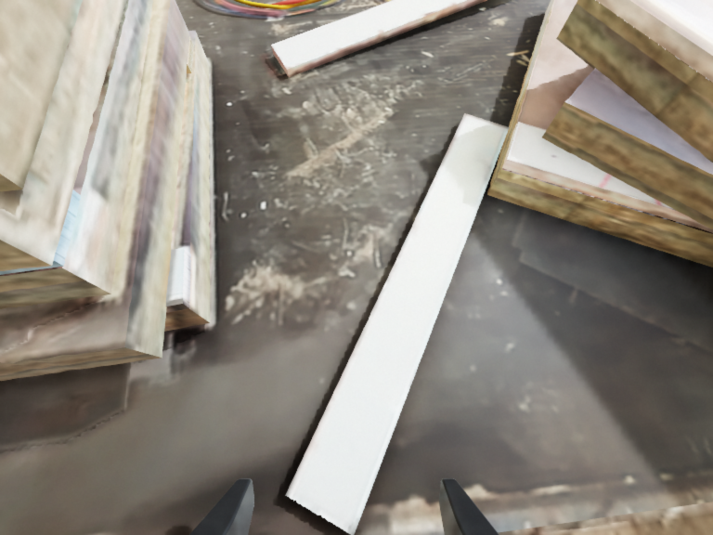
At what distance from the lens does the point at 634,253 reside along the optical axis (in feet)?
0.55

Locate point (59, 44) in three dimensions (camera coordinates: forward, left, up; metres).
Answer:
(0.087, 0.078, 0.059)

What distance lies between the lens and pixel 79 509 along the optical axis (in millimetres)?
123

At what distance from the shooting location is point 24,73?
0.07m

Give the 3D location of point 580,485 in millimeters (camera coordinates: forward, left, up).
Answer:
(127, -86, -84)

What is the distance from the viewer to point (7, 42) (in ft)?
0.23

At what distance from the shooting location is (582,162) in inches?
6.25

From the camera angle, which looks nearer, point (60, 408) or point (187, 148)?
point (60, 408)

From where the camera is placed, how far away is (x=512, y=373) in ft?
0.47

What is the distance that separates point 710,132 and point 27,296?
0.807 feet

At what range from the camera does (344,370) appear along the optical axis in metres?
0.14

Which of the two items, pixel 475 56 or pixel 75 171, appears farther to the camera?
pixel 475 56

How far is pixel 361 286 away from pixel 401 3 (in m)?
0.22

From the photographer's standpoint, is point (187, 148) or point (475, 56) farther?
point (475, 56)

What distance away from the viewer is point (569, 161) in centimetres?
15.9

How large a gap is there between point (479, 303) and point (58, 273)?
0.16 metres

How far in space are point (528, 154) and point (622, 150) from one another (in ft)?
0.12
